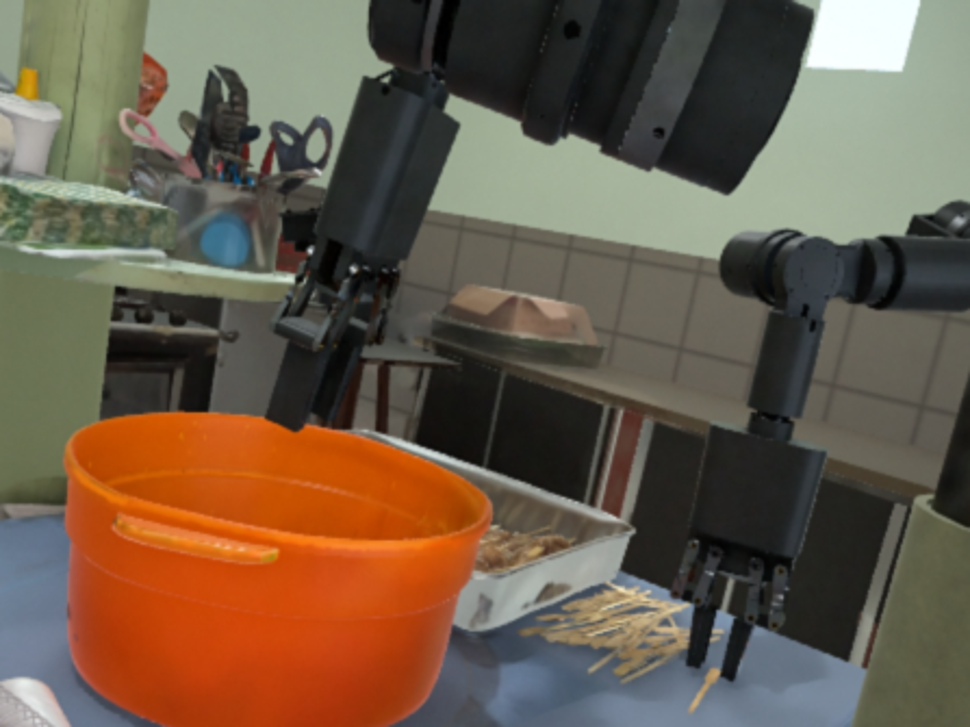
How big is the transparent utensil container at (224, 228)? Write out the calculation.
True size ~ 6.2 cm
Opposite edges: (190, 238), (253, 238)
Size in the image = 253 - 190 = 63 px
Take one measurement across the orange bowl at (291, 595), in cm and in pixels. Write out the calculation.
True size ~ 25.1 cm
Opposite edges: (69, 550), (455, 614)
Size in the image = sqrt((455 - 69)**2 + (614 - 550)**2) = 391 px
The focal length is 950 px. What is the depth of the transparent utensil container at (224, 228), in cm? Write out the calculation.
Distance = focal length * true size / size in the image = 950 * 6.2 / 63 = 93.5 cm
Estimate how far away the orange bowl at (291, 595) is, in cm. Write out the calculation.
Distance = focal length * true size / size in the image = 950 * 25.1 / 391 = 61.0 cm
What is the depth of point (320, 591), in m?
0.561
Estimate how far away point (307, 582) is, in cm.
55.7
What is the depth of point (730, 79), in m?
0.296
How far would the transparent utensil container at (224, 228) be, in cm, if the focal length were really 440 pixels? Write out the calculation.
Distance = focal length * true size / size in the image = 440 * 6.2 / 63 = 43.3 cm
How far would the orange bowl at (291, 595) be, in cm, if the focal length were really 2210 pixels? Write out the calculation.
Distance = focal length * true size / size in the image = 2210 * 25.1 / 391 = 141.9 cm
